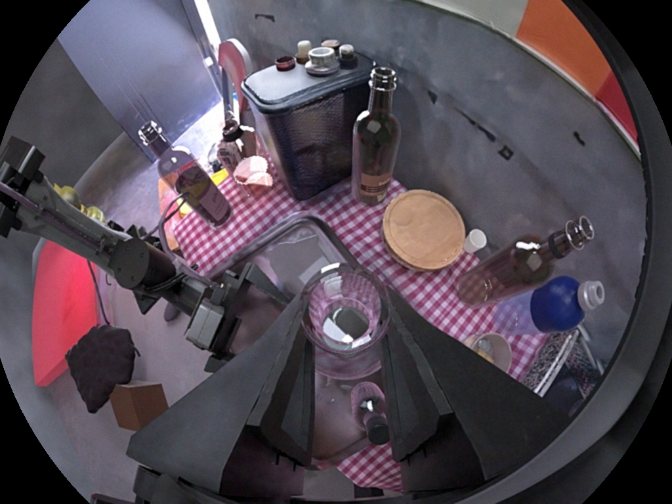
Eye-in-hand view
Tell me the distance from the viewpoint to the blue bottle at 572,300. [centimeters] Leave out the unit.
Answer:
20.3
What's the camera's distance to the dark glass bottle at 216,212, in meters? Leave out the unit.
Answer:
0.427
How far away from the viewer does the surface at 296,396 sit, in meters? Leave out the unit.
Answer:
0.074
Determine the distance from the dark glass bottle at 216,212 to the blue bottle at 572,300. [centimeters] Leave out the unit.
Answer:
59.9
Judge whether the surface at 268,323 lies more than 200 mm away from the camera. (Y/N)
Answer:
Y
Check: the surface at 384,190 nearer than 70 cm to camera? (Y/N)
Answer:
Y
